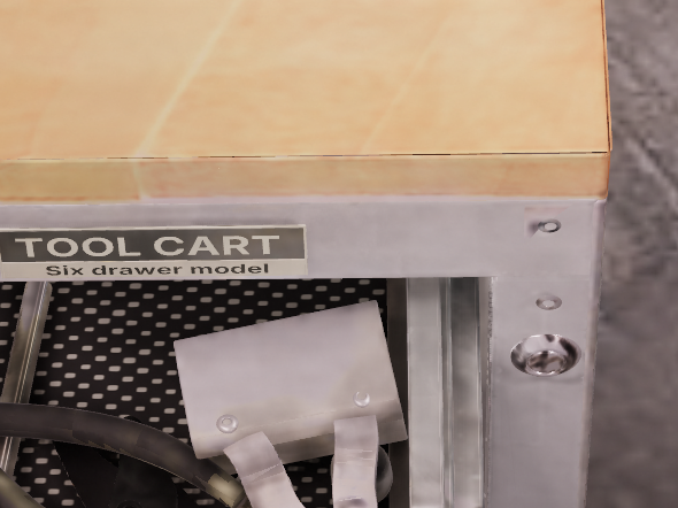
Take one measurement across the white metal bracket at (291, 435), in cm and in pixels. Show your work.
Physical span ≈ 6.4 cm
Edges: (196, 456), (401, 413)
Span in pixels = √((401 - 196)² + (456 - 413)²) = 209 px
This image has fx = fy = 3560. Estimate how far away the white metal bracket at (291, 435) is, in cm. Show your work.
Depth = focal length × physical span / span in pixels = 3560 × 6.4 / 209 = 109.0 cm
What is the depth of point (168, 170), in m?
1.034
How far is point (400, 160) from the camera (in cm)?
102.6
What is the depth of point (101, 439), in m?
1.094
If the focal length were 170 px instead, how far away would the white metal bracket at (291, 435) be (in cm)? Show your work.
Depth = focal length × physical span / span in pixels = 170 × 6.4 / 209 = 5.2 cm
